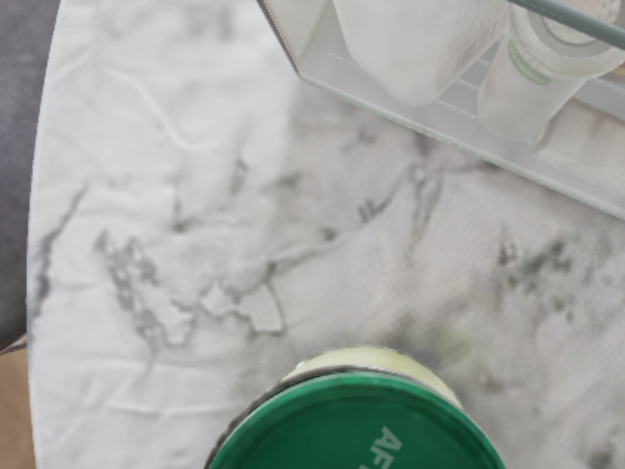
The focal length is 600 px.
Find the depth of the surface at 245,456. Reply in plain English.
That's 16.1 cm.
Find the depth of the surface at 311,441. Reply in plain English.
That's 15.9 cm.
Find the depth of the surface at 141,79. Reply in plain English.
That's 24.7 cm.
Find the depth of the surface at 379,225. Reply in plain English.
That's 22.9 cm.
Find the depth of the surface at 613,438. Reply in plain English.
That's 20.9 cm.
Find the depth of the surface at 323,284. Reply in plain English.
That's 22.9 cm.
